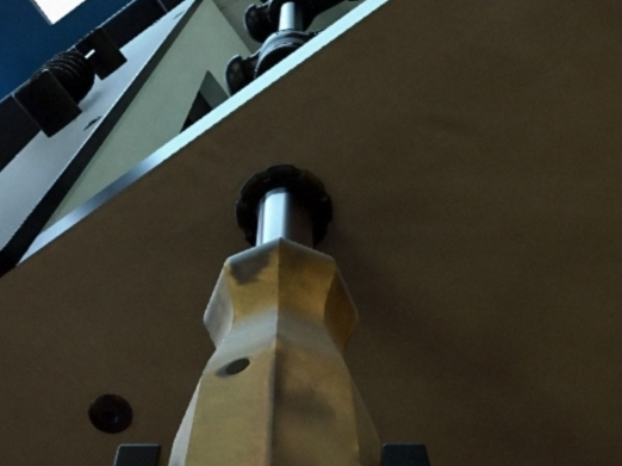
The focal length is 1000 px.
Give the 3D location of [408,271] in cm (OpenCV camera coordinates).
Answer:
(3.0, 1.2, 30.8)

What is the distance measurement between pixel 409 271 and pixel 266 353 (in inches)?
5.43

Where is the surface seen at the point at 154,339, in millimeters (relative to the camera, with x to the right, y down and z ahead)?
(-50, 33, 315)

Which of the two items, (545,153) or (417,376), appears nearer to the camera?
(545,153)

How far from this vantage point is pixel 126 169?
455 millimetres

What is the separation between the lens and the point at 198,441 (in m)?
0.156

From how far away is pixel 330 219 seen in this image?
0.299 meters

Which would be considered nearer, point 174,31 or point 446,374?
point 446,374

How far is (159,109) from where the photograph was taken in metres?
0.565

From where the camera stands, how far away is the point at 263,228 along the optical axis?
10.68 inches

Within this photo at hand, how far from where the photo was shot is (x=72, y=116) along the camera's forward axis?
0.571 m

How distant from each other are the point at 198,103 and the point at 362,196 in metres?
0.732

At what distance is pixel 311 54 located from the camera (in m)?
0.285

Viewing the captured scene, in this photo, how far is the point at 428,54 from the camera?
0.933ft

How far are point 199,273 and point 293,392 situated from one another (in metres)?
0.147

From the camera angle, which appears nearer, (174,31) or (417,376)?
(417,376)

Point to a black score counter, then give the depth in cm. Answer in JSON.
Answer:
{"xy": [39, 101], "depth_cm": 56.3}

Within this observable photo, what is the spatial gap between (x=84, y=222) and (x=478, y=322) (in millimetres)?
126
